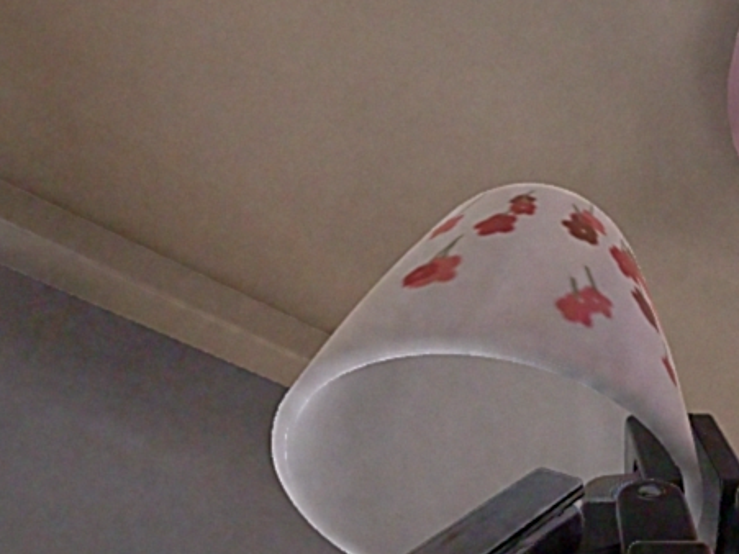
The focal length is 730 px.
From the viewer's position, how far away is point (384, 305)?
14.3 centimetres

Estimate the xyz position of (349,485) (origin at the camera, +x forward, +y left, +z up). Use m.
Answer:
(0.179, 0.004, -0.052)

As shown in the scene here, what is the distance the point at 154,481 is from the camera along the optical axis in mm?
350

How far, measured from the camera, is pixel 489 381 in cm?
21.4

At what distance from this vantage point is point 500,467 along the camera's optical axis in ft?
0.65

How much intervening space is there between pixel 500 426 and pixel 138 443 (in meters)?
0.21

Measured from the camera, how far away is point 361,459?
0.602 ft

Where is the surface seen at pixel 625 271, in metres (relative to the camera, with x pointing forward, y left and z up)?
(0.159, -0.058, 0.001)

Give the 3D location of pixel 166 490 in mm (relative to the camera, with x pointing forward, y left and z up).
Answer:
(347, 87, -99)

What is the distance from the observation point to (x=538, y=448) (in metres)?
0.20

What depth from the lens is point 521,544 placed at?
0.10 meters

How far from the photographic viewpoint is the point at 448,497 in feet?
0.63

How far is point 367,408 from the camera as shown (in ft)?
0.61

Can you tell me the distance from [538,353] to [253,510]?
0.861 ft
